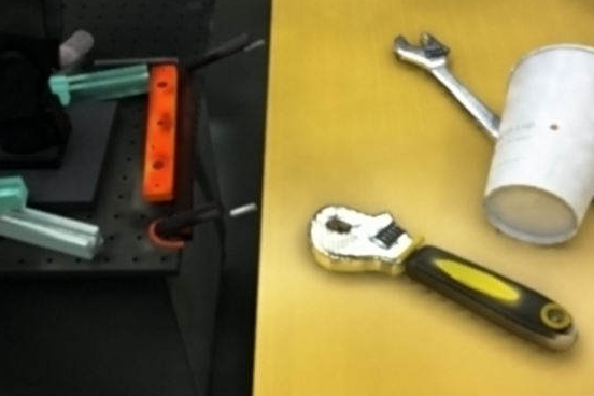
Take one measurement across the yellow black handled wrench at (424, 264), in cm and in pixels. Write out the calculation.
Physical size ≈ 16.6 cm
Edge pixels: (308, 221), (574, 321)
Size in the image = √((574 - 308)² + (321 - 221)²) = 284 px
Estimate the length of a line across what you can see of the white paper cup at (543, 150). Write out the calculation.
Physical size ≈ 12.8 cm
Edge pixels: (503, 232), (593, 49)
Size in the image = √((593 - 503)² + (232 - 49)²) = 204 px
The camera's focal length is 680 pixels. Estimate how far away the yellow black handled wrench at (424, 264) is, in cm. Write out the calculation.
Depth = focal length · physical size / size in the image = 680 · 16.6 / 284 = 39.7 cm
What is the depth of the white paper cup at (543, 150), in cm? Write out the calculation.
Depth = focal length · physical size / size in the image = 680 · 12.8 / 204 = 42.7 cm
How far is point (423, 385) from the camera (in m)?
0.378
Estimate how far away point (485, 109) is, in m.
0.514
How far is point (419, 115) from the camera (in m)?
0.521
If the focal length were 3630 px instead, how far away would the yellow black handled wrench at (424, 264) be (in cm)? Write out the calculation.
Depth = focal length · physical size / size in the image = 3630 · 16.6 / 284 = 212.2 cm
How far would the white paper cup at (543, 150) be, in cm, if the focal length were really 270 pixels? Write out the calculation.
Depth = focal length · physical size / size in the image = 270 · 12.8 / 204 = 16.9 cm
